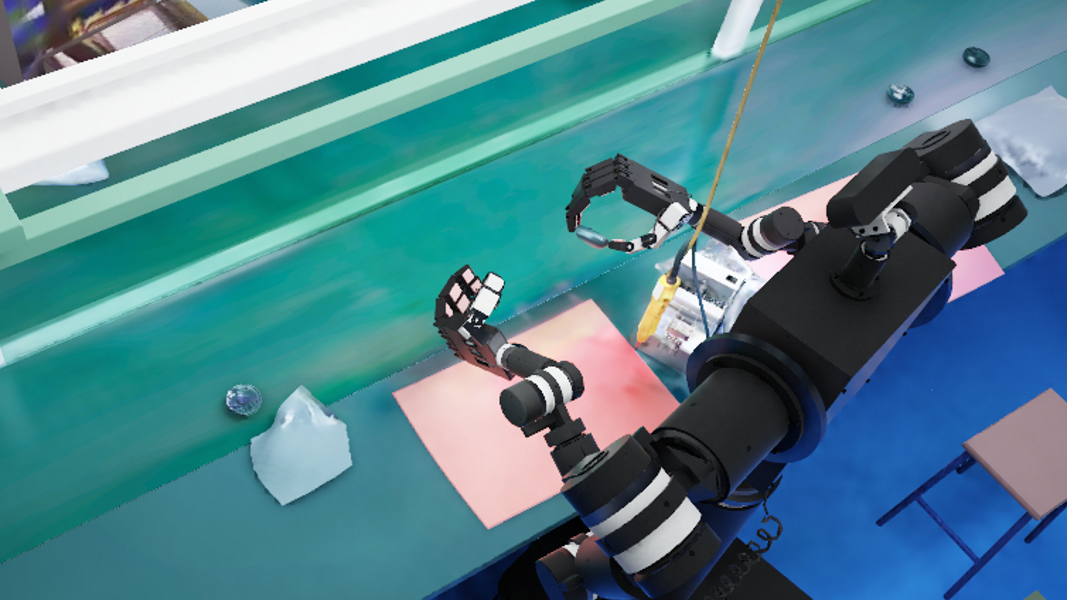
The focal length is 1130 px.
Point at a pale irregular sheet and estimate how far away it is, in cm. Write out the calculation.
Location: (297, 460)
Endpoints: (264, 486), (336, 414)
Size in pixels = sqrt((336 - 264)^2 + (486 - 414)^2) = 102 px
Actual size: about 20.7 cm
Distance from the camera = focal length * actual size / size in pixels = 1130 * 20.7 / 102 = 229.3 cm
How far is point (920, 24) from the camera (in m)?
3.078
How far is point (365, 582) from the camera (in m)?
2.062
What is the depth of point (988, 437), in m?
2.749
